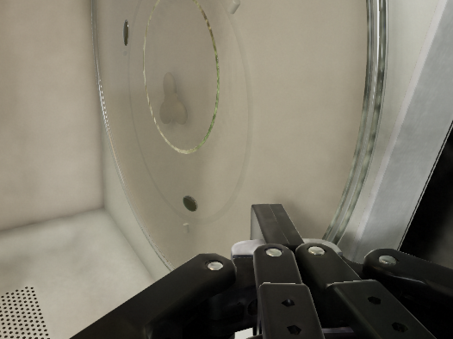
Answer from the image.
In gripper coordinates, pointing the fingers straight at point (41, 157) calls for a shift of 6.3 in left and 1.2 in down.
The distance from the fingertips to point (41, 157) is 10.2 in.
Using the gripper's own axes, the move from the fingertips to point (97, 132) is 4.4 in left, 0.5 in down and 8.8 in forward.
